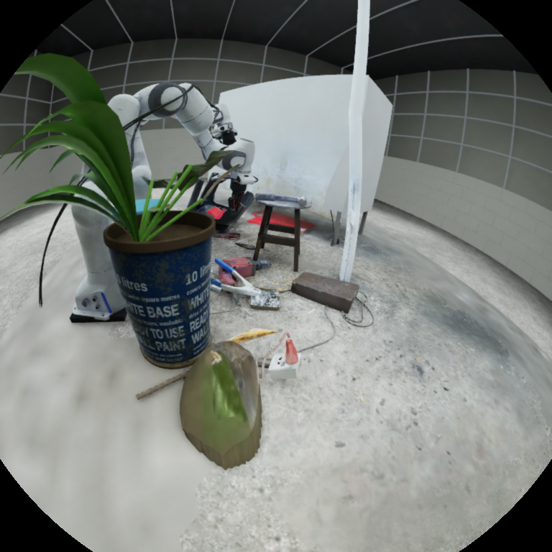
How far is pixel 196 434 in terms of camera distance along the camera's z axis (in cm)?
31.8

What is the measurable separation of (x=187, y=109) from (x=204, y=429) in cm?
79.4

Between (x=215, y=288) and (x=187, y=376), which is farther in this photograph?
(x=215, y=288)

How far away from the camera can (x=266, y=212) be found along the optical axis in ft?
2.956

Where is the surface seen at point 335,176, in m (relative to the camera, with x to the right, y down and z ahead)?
(0.332, -0.557, 1.166)

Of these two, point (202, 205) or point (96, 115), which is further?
point (202, 205)

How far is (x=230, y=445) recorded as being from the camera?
0.306 meters

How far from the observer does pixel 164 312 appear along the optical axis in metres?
0.384

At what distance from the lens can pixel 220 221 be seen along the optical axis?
1204 mm

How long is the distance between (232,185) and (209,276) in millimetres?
613

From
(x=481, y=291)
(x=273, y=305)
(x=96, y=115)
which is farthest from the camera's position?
(x=481, y=291)

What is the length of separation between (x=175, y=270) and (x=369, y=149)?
1313 millimetres

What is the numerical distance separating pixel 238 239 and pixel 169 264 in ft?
2.862

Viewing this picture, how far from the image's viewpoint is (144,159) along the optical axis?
922 millimetres

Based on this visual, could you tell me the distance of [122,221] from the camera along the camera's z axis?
0.326 m

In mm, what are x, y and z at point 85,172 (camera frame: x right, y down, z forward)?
(-504, -275, 411)

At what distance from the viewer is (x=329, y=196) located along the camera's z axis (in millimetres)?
1227

